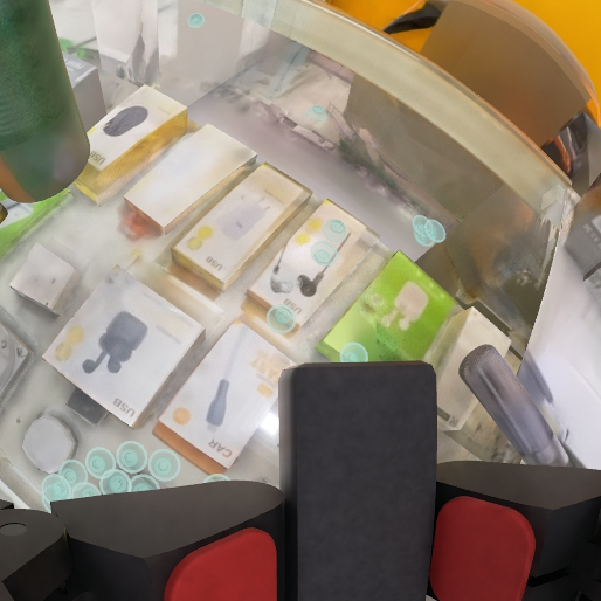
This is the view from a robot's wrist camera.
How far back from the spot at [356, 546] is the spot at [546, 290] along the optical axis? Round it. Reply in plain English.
My estimate is 0.15 m.
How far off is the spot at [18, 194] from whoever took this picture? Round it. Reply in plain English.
Approximately 0.15 m.
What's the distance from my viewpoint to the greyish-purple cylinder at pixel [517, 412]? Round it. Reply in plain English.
About 0.16 m.
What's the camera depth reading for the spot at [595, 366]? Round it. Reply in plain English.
0.22 m.
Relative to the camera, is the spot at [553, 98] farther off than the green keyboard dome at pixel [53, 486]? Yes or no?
Yes
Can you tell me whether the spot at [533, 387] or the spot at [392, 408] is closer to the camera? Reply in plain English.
The closer one is the spot at [392, 408].
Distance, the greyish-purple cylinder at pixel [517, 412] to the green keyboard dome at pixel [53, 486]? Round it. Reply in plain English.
Somewhere around 0.22 m.
